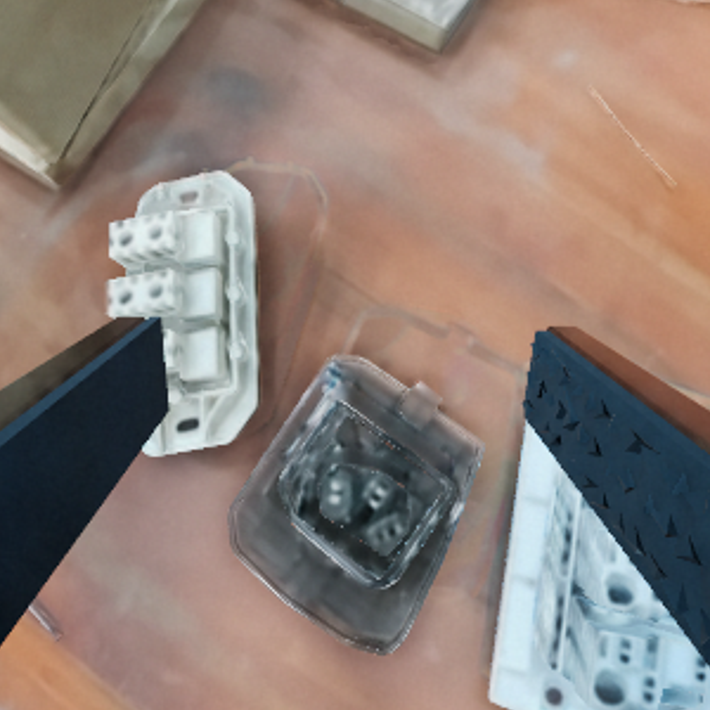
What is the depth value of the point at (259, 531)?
17.5 centimeters

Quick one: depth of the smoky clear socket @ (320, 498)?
15.4 centimeters

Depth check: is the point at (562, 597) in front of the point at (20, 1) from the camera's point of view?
no

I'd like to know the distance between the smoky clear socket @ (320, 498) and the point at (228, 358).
5.6 centimeters

